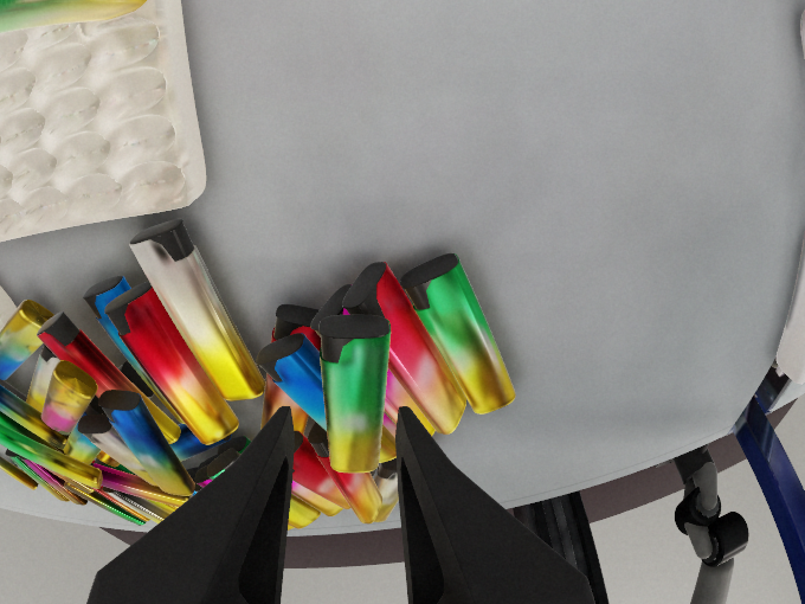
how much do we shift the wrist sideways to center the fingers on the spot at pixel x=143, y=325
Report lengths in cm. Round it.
7 centimetres to the left to line up with the spot at pixel x=143, y=325.
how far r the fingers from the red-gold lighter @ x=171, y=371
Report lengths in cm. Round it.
That's about 7 centimetres.
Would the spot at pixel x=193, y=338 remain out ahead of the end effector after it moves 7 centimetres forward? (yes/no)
no
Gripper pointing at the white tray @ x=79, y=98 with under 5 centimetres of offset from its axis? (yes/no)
no
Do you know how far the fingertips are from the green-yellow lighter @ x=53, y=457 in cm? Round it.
Roughly 20 centimetres.
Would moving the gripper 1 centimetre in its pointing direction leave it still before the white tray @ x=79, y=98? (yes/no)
yes
